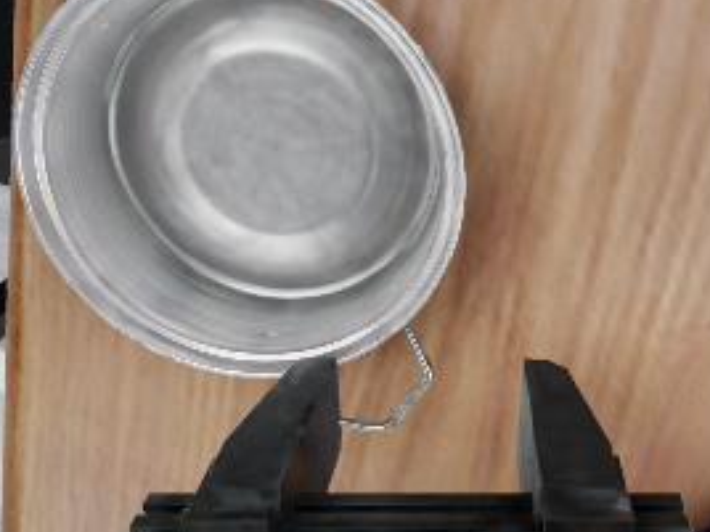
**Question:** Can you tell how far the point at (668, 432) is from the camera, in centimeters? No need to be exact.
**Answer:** 23 cm.

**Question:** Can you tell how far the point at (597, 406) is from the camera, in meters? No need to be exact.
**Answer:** 0.23 m.

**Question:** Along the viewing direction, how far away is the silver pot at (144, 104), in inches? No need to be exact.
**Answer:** 9 in.

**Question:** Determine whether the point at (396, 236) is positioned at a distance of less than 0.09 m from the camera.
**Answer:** No.

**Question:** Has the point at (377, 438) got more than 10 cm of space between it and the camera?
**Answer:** Yes.

